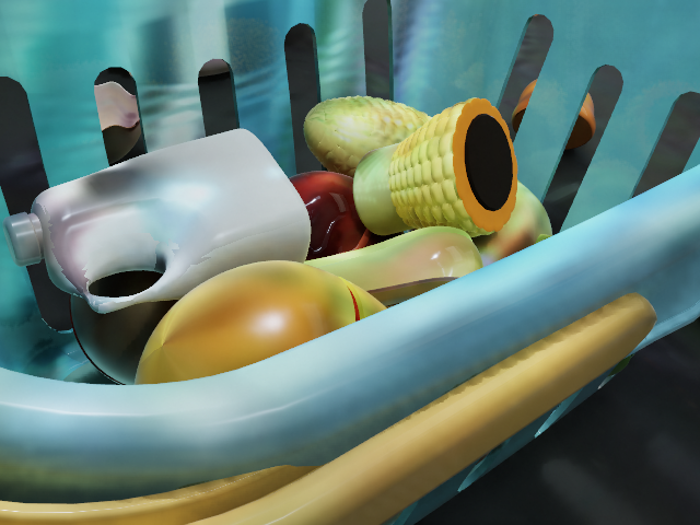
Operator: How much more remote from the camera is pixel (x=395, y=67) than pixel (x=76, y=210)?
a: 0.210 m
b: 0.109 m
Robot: b
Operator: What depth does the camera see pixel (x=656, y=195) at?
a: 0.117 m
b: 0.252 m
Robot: a
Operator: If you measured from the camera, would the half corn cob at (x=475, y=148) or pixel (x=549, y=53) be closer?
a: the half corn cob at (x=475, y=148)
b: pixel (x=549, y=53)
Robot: a
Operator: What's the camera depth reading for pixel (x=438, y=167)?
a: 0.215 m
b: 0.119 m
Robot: a
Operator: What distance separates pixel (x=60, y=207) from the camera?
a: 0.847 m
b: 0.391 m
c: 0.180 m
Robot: c
